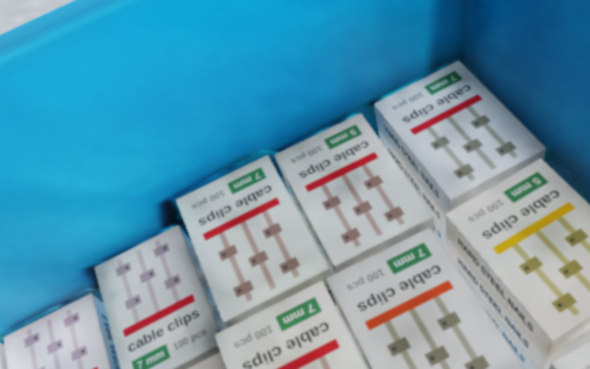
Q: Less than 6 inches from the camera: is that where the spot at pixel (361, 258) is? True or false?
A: false
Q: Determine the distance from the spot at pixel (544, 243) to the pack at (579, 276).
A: about 1 inch
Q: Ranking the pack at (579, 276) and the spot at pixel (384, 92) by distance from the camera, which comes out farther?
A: the spot at pixel (384, 92)
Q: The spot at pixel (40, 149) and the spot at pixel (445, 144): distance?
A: about 9 inches
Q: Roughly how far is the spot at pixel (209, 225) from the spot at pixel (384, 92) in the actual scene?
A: about 6 inches
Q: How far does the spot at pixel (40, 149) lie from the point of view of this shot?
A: about 13 inches
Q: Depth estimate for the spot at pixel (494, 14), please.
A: about 14 inches
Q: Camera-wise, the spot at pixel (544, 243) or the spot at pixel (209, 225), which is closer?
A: the spot at pixel (544, 243)
